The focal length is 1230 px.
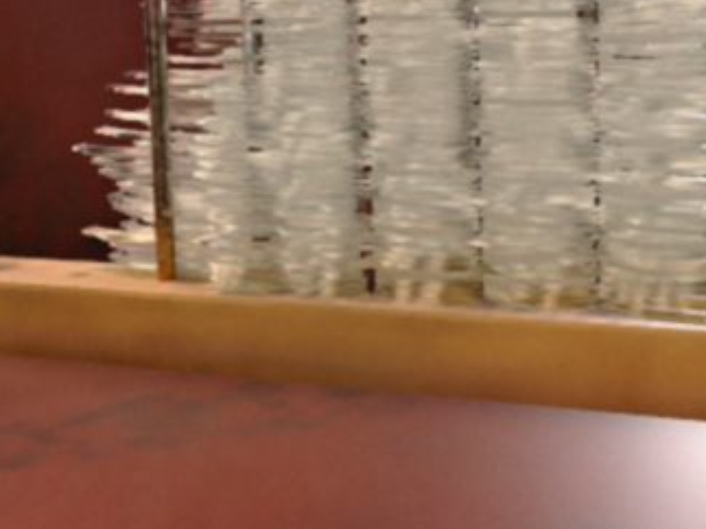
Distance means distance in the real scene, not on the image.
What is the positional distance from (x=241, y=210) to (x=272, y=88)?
34 mm

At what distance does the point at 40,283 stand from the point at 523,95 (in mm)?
139

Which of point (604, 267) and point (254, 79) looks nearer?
point (604, 267)

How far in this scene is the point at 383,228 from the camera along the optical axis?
291mm

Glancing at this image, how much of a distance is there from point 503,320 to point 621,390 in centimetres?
3.0

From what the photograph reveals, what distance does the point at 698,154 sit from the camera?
24.8 centimetres

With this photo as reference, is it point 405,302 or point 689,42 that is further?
point 405,302

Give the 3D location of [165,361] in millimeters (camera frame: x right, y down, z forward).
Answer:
(-46, 24, 313)

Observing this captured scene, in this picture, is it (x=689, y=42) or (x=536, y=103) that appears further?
(x=536, y=103)

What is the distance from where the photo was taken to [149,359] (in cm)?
31.5

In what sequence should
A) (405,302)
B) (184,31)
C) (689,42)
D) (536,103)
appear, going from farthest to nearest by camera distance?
1. (184,31)
2. (405,302)
3. (536,103)
4. (689,42)

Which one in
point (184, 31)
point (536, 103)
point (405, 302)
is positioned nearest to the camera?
point (536, 103)

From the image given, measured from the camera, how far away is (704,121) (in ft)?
0.800

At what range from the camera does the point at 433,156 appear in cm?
27.7

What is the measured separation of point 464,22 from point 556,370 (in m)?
0.079

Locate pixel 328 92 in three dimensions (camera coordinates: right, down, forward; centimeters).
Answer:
(-0.6, -4.0, 28.8)

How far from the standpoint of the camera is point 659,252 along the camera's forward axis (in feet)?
0.843

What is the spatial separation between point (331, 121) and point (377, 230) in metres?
0.030

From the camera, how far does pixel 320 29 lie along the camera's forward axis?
11.18 inches

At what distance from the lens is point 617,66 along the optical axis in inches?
10.50

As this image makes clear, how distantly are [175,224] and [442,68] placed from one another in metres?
0.089

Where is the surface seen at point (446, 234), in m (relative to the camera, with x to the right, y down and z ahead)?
(0.021, -0.007, 0.279)

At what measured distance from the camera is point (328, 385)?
293 mm
